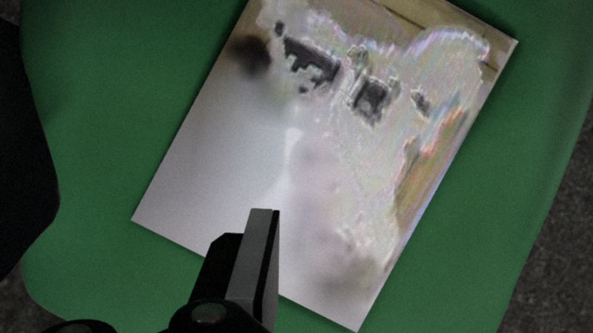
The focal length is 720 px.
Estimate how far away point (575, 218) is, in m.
1.123
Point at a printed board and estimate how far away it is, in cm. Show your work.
Pixel: (368, 141)
Opposite edges: (212, 67), (437, 188)
Apparent size = sqrt((437 - 212)^2 + (188 - 67)^2) = 255 px
Actual size: about 21.7 cm
Distance = focal length * actual size / apparent size = 720 * 21.7 / 255 = 61.3 cm
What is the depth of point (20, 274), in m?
1.093
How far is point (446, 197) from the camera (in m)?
0.626
